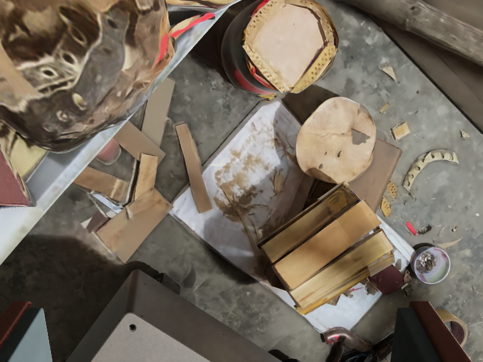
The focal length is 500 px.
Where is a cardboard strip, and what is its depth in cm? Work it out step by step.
Location: (161, 94)
Opposite edges: (145, 108), (167, 113)
Span in the image = √((167 - 145)² + (113 - 108)²) = 23 px
Actual span ≈ 4.7 cm
Depth = focal length × actual span / span in the image = 500 × 4.7 / 23 = 102.2 cm
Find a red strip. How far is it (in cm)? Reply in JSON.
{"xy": [175, 34], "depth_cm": 55.9}
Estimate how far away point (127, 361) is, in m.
0.74
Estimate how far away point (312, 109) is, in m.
1.14
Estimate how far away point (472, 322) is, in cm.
128.5
